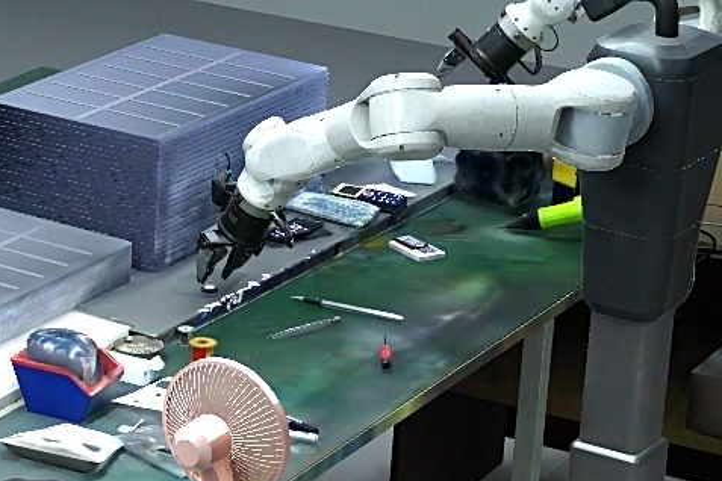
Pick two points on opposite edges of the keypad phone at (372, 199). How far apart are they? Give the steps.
Real span ≈ 13.6 cm
Opposite edges: (327, 191), (407, 206)
Span in pixels = √((407 − 327)² + (206 − 191)²) = 81 px
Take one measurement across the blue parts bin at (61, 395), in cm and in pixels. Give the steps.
Real span ≈ 13.5 cm
Opposite edges: (19, 390), (111, 400)
Span in pixels = √((111 − 19)² + (400 − 390)²) = 93 px
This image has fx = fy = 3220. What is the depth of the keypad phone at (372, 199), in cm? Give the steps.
Distance = focal length × real span ÷ span in pixels = 3220 × 13.6 ÷ 81 = 540.6 cm
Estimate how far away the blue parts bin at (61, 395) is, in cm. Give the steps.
Distance = focal length × real span ÷ span in pixels = 3220 × 13.5 ÷ 93 = 467.4 cm
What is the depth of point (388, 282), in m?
5.078
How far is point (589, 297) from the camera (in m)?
4.812
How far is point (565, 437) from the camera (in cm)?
638.8
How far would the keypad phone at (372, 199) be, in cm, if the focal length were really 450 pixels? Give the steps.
Distance = focal length × real span ÷ span in pixels = 450 × 13.6 ÷ 81 = 75.6 cm
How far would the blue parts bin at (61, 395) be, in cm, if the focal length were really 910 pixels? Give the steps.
Distance = focal length × real span ÷ span in pixels = 910 × 13.5 ÷ 93 = 132.1 cm
